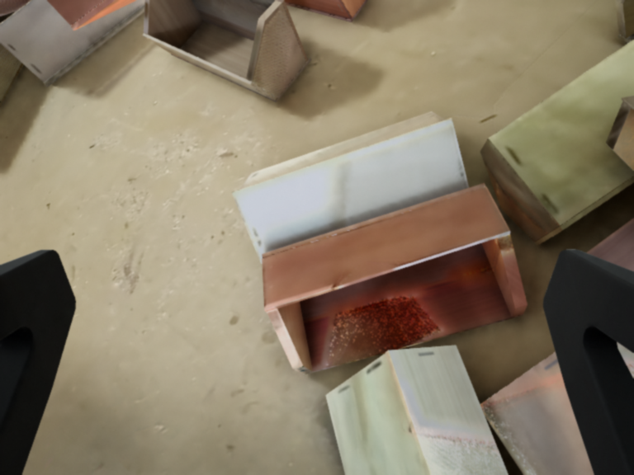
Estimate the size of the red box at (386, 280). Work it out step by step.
Actual size: about 12.2 cm
Opposite edges: (267, 313), (513, 246)
Apparent size = sqrt((513 - 267)^2 + (313 - 246)^2) = 255 px
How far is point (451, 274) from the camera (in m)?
0.274
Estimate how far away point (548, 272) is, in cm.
26.3
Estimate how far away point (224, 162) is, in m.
0.356
